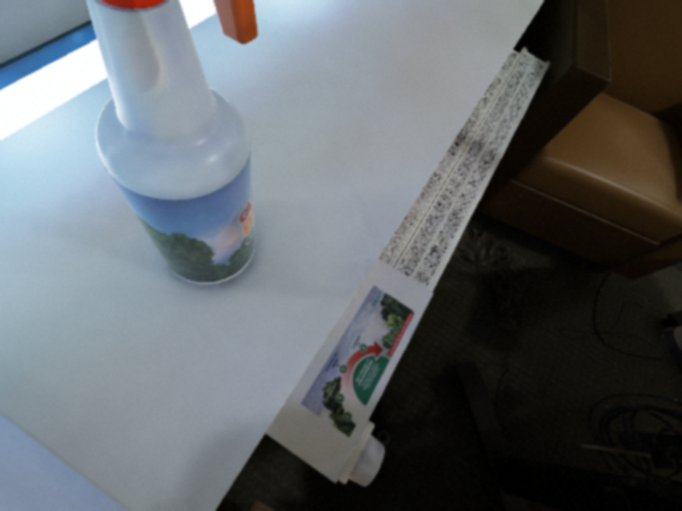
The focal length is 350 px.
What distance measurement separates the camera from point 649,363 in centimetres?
133.2

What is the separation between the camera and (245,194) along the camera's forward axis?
242mm

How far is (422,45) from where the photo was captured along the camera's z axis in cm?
55.3

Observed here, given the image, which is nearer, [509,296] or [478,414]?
[478,414]

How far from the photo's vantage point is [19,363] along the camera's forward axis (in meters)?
0.271

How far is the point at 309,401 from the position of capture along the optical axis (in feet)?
1.501

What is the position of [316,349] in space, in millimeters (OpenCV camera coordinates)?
(-23, 87, 321)

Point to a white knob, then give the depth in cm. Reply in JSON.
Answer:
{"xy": [360, 471], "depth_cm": 45.1}

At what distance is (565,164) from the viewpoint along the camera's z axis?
1.047 meters

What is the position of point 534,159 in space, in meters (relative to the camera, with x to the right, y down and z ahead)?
(0.591, -0.295, 1.058)

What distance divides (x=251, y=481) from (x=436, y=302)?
797mm

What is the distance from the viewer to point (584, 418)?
46.67 inches

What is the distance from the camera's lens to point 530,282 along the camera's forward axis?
4.514ft

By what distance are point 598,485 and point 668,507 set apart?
0.124 meters

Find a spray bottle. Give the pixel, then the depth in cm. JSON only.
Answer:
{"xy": [159, 167], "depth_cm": 18.3}

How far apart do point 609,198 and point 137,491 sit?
4.360 feet

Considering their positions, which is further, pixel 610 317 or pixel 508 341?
pixel 610 317

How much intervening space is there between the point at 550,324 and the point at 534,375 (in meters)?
0.224
